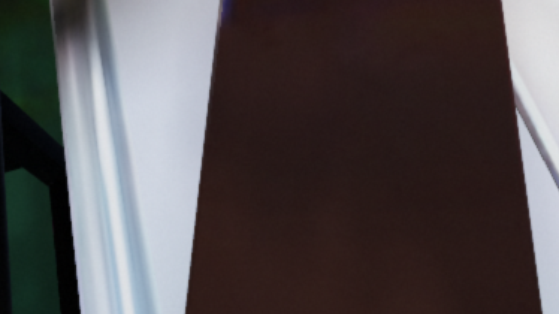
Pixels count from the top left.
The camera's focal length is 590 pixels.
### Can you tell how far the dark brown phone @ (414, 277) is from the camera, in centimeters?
Estimated at 13 cm.

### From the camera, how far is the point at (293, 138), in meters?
About 0.14 m.

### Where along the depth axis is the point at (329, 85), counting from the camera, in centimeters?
Somewhere near 15 cm.

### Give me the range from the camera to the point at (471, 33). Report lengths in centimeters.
Around 15 cm.

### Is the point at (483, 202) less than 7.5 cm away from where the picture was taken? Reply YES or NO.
NO

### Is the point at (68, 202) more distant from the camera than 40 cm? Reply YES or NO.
YES

